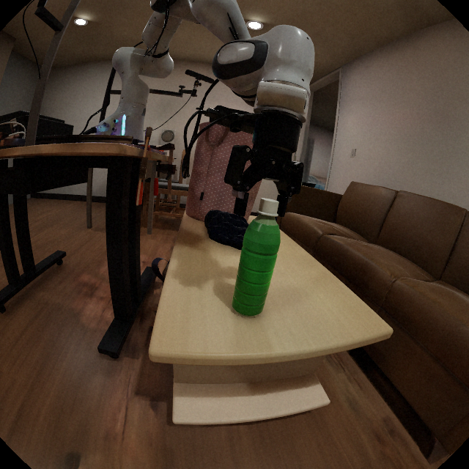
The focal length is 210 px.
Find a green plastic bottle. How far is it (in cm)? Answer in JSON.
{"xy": [259, 246], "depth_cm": 33.0}
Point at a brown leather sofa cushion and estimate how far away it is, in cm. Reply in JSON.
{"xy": [338, 251], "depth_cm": 101.5}
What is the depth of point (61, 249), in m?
1.292
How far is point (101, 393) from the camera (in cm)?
46.5
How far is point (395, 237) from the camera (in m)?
1.148
